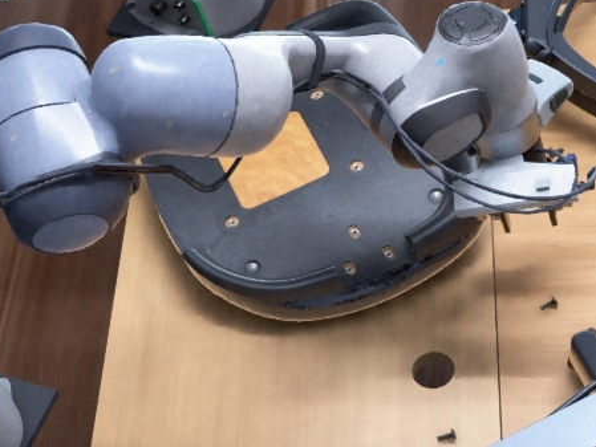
Input: Which one is closer to the lens, the spot at pixel (579, 369) or the spot at pixel (90, 268), in this image? Answer in a sentence.
Output: The spot at pixel (579, 369) is closer to the camera.
Input: Between the spot at pixel (275, 296) and the spot at pixel (579, 369), how far is it (feet)? Tell me briefly.
Output: Estimated: 1.3 ft.
Input: From the camera, how far is the spot at pixel (275, 296) (feet)? Tell me briefly.
Output: 5.3 ft.
Input: How much extra distance from the camera does the spot at pixel (538, 250) have compared with the spot at pixel (441, 125) (feet)? Tell me briefly.
Output: Just about 1.1 ft.
Input: How far from the camera would you say the spot at pixel (105, 425) is (feet)? Answer in a sentence.
Output: That's 5.3 ft.
Input: Please compute the straight-line distance between the spot at pixel (441, 125) and the spot at pixel (90, 268). Measure in feet. Tell me briefly.
Output: 5.1 ft
Input: The spot at pixel (319, 106) — depth (feet)? Tell me briefly.
Output: Somewhere near 5.8 ft.
